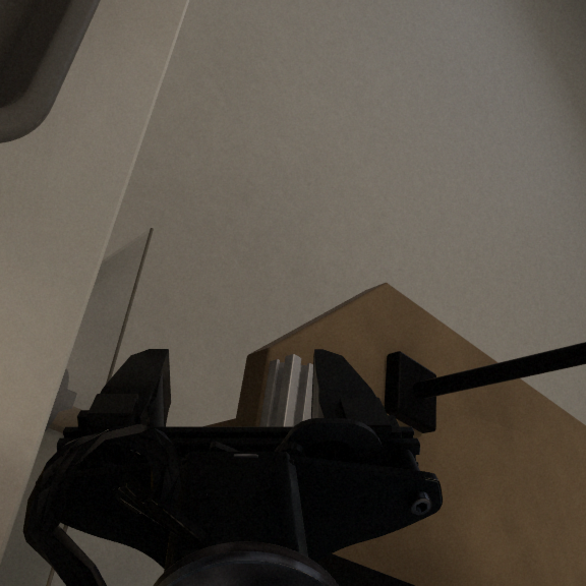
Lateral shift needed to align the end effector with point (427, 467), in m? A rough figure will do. 0.13 right
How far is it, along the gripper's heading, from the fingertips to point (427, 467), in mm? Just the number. 179
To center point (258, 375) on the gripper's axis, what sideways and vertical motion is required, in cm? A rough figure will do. 1 right / 7 down
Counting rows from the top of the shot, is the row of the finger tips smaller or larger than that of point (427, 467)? smaller
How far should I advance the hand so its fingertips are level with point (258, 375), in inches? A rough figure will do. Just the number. 5
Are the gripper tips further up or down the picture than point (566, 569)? up
